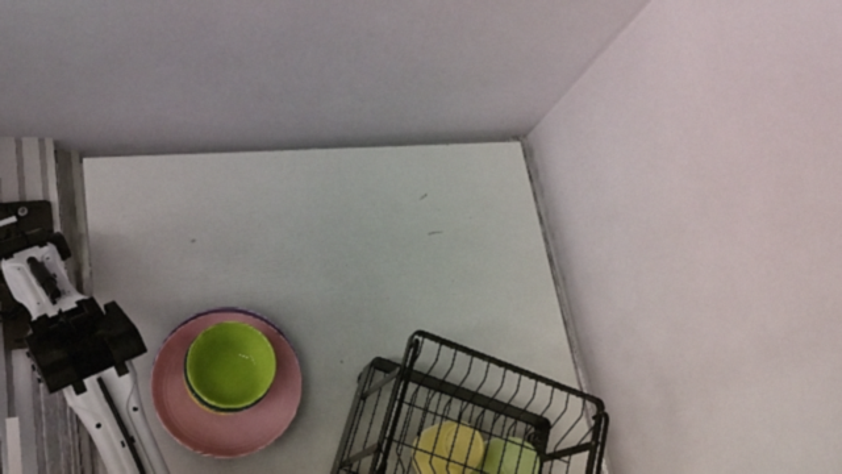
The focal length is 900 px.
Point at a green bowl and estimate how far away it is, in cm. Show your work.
Location: (224, 366)
Edges: (186, 364), (275, 364)
Size in the image = 275 − 186 = 89 px
True size ≈ 11.2 cm
Depth = focal length × true size / size in the image = 900 × 11.2 / 89 = 113.3 cm
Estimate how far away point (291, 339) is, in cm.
130.1
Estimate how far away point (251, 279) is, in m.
1.314
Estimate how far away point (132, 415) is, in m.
0.826
